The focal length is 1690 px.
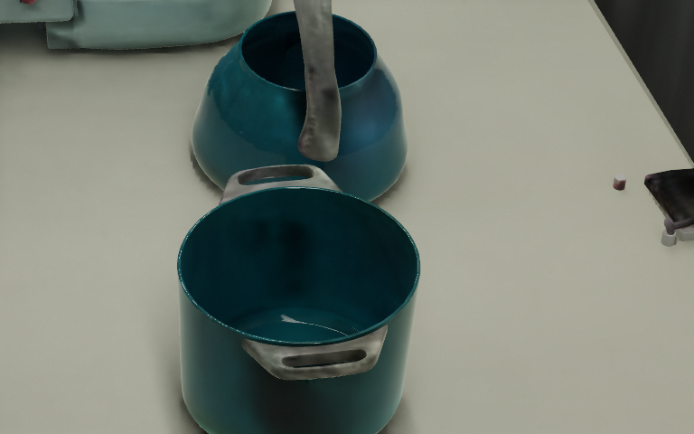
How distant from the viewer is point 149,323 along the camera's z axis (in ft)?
2.85

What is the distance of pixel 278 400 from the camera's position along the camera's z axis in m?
0.77

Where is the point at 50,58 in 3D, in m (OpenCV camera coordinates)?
(-0.184, -0.098, 1.051)

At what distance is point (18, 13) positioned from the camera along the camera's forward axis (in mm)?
1019

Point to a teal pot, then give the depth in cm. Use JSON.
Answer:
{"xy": [315, 286], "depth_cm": 86.4}

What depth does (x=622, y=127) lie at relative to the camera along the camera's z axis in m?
1.02

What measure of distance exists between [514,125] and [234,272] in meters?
0.25

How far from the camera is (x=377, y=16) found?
3.633 feet

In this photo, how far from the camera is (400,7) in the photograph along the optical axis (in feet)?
3.67

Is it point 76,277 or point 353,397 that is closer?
point 353,397

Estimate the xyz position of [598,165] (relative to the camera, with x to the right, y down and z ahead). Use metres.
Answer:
(0.148, -0.031, 0.994)

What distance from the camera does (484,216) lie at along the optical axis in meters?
0.95

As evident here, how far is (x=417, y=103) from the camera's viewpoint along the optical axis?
1033 millimetres

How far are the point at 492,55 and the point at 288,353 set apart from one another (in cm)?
39.5

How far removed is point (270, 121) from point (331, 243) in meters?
0.10

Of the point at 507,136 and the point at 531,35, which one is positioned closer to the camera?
the point at 507,136

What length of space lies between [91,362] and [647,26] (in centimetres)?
84.4

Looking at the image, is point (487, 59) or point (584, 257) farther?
point (487, 59)
